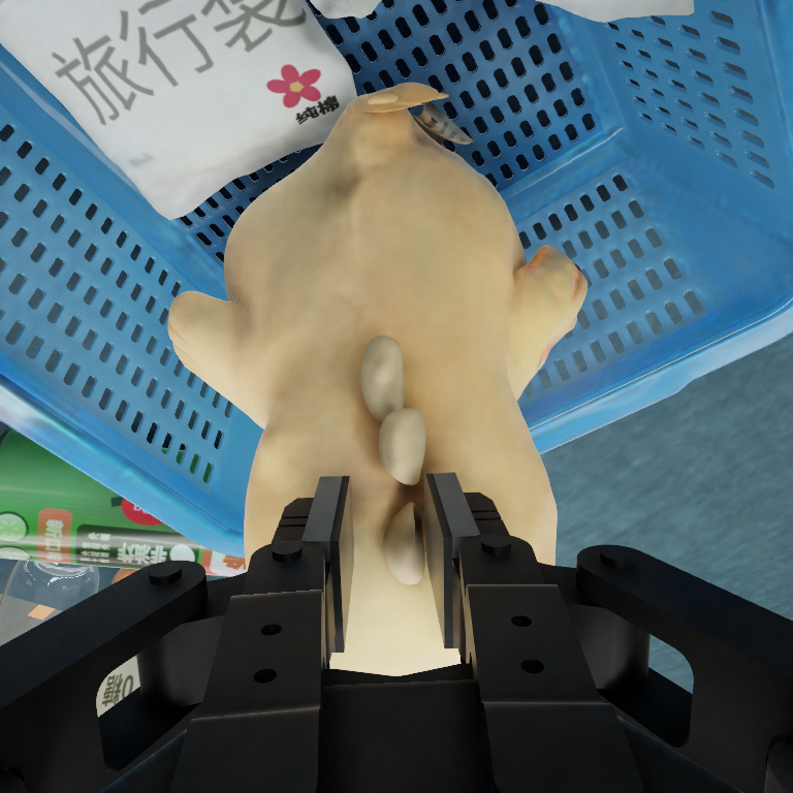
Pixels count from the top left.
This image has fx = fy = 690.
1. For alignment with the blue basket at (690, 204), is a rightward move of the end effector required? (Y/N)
Y
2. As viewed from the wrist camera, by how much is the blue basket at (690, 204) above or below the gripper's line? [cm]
up: 7.3 cm
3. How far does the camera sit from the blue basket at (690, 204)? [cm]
25.8 cm
